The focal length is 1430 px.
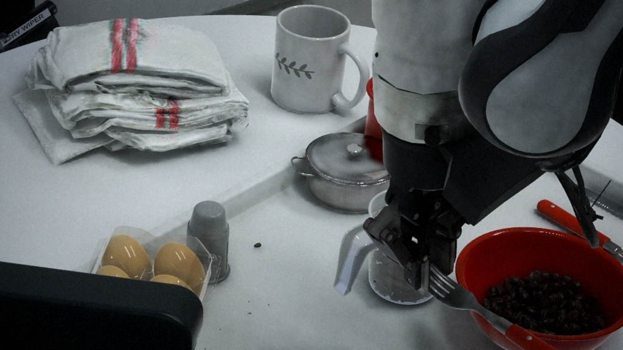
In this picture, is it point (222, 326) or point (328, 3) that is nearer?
point (222, 326)

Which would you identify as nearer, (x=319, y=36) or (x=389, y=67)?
(x=389, y=67)

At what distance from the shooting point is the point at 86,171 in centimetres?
145.6

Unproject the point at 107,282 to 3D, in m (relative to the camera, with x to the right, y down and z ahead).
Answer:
(-0.085, 0.045, 0.596)

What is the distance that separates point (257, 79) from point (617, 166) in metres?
0.419

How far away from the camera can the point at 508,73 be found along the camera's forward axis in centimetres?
90.7

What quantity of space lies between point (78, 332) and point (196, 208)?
70.9 centimetres

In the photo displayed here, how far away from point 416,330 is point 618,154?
0.419 metres

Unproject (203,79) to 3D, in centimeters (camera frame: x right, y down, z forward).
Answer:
(-11.2, -10.0, 148.5)

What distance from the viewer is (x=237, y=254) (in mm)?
1353

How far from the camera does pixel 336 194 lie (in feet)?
4.643

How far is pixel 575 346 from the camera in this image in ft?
4.004

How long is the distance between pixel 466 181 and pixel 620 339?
35.6 centimetres

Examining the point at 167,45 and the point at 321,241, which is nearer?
the point at 321,241

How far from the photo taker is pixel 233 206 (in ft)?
4.583

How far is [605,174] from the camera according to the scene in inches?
58.47

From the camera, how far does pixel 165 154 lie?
4.910 feet
